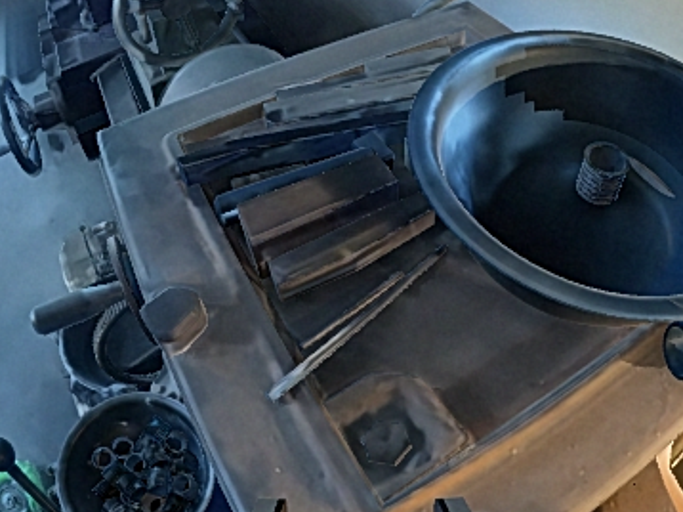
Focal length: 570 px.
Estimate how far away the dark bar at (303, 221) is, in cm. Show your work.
Real span: about 8.4 cm
Edges: (247, 242), (398, 186)
Span in the image = sqrt((398 - 247)^2 + (242 - 186)^2) = 161 px
Depth = focal length * real span / span in the image = 570 * 8.4 / 161 = 29.7 cm
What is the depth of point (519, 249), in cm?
29.8
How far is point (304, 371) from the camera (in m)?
0.246
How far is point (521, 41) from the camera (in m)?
0.321
